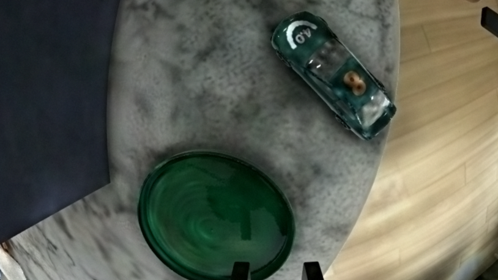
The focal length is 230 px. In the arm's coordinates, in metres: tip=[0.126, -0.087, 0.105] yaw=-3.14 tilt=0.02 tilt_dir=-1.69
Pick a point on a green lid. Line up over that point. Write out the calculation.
Green lid: at (180, 227)
Where the gripper would land: (274, 248)
Gap right in the picture ~ -0.053 m
Gap up in the picture ~ 0.012 m
Picture right, in the arm's axes = (cos(yaw), sin(yaw)) = (cos(-3.14), sin(-3.14)) = (-1.000, -0.002)
Picture up, in the arm's axes = (-sin(yaw), cos(yaw)) = (0.002, -1.000)
Move = gap right * picture right + gap up * picture up = -0.053 * (-1.000, -0.002) + 0.012 * (0.002, -1.000) = (0.053, -0.012) m
Goal = tip + move = (0.126, -0.087) + (0.053, -0.012) = (0.179, -0.099) m
Distance to move = sqrt(0.053**2 + (-0.012)**2) = 0.054 m
Already lined up (within 0.02 m)? 0.054 >= 0.02, so no
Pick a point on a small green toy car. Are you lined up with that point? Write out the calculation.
Small green toy car: at (293, 45)
Where the gripper would land: (274, 248)
Gap right in the picture ~ 0.008 m
Gap up in the picture ~ 0.107 m
Picture right, in the arm's axes = (cos(yaw), sin(yaw)) = (cos(-3.14), sin(-3.14)) = (-1.000, -0.002)
Picture up, in the arm's axes = (-sin(yaw), cos(yaw)) = (0.002, -1.000)
Move = gap right * picture right + gap up * picture up = 0.008 * (-1.000, -0.002) + 0.107 * (0.002, -1.000) = (-0.008, -0.107) m
Goal = tip + move = (0.126, -0.087) + (-0.008, -0.107) = (0.118, -0.194) m
Distance to move = sqrt((-0.008)**2 + (-0.107)**2) = 0.107 m
Lined up (within 0.02 m)? 0.107 >= 0.02, so no
